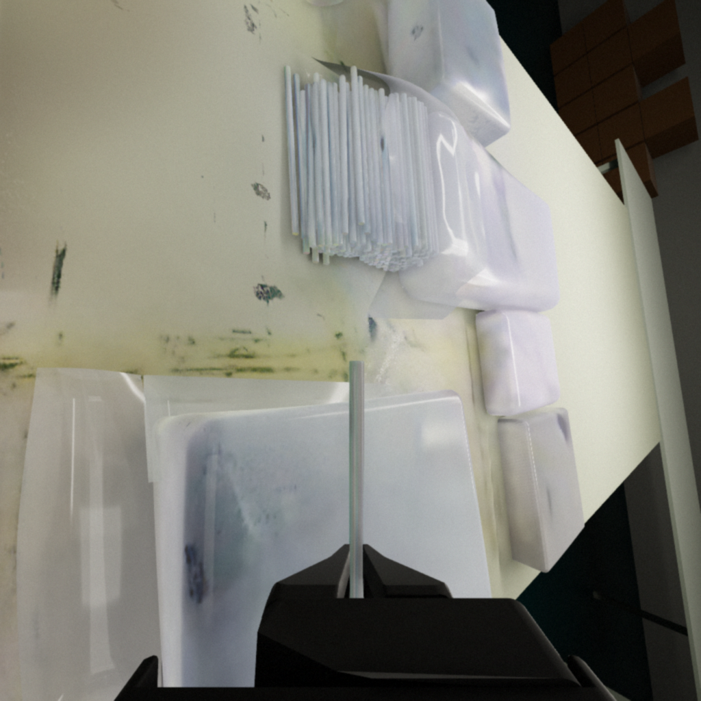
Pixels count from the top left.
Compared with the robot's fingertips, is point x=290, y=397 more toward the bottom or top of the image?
top
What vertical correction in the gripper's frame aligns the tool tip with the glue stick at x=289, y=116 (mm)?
390 up
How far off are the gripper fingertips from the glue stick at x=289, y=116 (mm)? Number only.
440
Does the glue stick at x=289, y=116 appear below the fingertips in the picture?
no
